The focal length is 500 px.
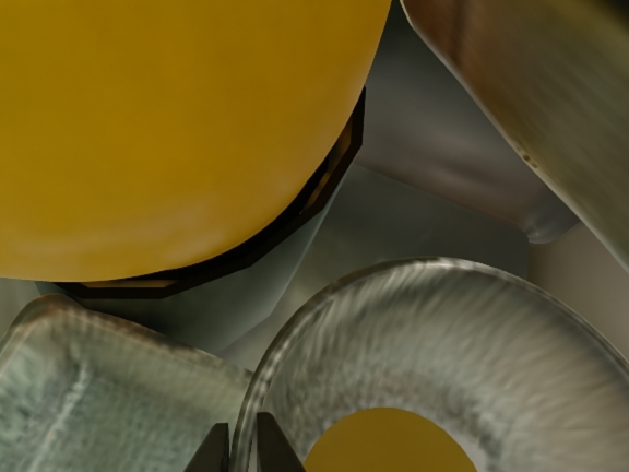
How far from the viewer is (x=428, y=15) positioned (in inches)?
7.00

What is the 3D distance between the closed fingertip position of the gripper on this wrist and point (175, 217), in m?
0.051

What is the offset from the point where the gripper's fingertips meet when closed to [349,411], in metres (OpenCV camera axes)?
(0.027, 0.011, 0.052)

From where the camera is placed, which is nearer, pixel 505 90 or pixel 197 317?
pixel 505 90

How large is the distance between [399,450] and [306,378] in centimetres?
3.6

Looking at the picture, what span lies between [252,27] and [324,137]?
5.1 cm

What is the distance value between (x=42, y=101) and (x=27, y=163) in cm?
1.3

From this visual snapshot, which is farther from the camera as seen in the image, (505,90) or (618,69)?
(505,90)

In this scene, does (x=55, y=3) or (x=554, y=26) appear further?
(x=554, y=26)

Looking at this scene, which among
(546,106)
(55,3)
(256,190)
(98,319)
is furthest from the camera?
(98,319)

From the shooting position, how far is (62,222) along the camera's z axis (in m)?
0.097

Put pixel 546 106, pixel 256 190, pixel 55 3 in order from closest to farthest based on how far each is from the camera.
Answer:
pixel 55 3 < pixel 256 190 < pixel 546 106

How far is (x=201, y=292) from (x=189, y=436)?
0.070m

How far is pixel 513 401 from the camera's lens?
0.531ft

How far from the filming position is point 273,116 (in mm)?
104

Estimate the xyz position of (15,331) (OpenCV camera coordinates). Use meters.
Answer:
(-0.100, 0.032, 0.163)

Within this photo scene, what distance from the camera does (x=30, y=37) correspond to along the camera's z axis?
0.067m

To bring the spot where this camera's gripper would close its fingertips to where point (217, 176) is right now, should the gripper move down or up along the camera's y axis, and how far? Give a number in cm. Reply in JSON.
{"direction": "up", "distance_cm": 5.7}

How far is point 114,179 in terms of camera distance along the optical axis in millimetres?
92

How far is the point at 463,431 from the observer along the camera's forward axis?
16.6 centimetres

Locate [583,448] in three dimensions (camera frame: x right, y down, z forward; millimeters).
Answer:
(77, 61, 149)

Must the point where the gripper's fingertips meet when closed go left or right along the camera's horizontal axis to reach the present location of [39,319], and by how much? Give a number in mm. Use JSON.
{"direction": "left", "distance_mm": 79}

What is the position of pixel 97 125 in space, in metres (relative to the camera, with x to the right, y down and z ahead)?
(-0.036, -0.018, 0.081)

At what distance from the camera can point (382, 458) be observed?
14.9 centimetres

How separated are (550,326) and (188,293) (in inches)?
4.31

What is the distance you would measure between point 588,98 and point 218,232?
10.4 cm

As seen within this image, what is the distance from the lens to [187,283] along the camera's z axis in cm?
16.1
